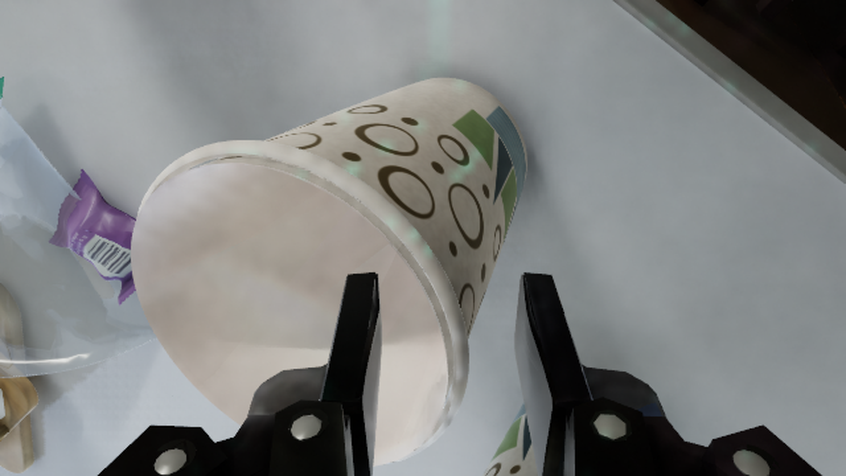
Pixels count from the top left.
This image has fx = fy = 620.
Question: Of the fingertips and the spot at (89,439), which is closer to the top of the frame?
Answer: the fingertips

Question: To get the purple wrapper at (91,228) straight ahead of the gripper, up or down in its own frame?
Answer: down

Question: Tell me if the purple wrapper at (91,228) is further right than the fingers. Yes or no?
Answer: no

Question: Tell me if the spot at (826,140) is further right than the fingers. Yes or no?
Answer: yes

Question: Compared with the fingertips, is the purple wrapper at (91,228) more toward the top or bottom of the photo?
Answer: top

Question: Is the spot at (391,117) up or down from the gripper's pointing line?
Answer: up

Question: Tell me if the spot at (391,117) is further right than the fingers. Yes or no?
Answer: no

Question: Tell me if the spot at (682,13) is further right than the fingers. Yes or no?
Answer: yes

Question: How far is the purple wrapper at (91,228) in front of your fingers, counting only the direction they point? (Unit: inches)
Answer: 6.5 in

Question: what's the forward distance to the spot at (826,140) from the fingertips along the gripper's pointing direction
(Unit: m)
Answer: 0.088 m

